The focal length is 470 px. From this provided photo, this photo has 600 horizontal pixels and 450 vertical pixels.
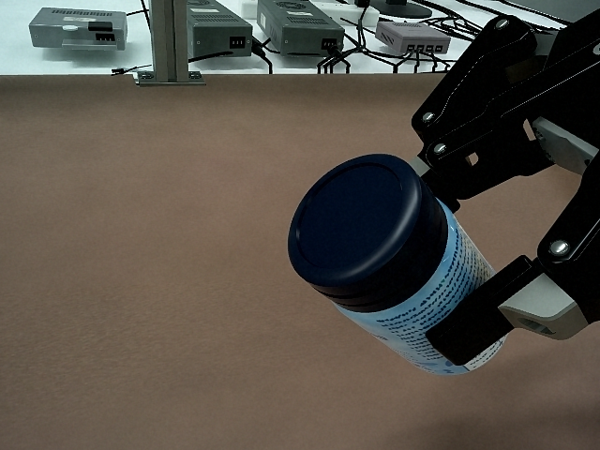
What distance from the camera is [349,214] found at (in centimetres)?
13.6

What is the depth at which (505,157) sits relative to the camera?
0.180 m

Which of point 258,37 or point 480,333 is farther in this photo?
point 258,37

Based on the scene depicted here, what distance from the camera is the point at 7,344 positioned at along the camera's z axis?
0.254 metres

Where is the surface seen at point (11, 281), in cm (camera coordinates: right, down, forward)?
(-17.9, 3.5, 29.2)

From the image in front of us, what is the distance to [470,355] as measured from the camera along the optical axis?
147 millimetres

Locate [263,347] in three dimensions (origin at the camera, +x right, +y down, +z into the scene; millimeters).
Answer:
(-21, 71, 271)

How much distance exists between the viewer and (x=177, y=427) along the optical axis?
227mm

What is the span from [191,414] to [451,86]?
19.3cm

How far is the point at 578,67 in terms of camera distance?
14.8 cm

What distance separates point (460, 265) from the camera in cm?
13.6

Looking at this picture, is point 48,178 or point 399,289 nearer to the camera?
point 399,289

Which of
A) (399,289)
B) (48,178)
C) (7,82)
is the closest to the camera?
(399,289)

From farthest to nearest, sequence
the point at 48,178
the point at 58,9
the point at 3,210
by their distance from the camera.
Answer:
1. the point at 58,9
2. the point at 48,178
3. the point at 3,210

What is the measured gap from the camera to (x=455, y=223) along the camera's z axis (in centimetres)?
13.9

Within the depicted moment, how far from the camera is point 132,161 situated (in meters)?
0.426

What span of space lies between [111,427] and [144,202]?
0.195m

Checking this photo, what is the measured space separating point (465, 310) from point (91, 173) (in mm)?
355

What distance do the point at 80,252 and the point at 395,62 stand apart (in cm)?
67.2

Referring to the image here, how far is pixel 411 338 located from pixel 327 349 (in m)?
0.137

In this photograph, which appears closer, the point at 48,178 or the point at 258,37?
the point at 48,178

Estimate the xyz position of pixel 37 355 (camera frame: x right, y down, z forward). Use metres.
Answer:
(-0.140, 0.070, 0.251)

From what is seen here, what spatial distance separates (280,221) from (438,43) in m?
0.608
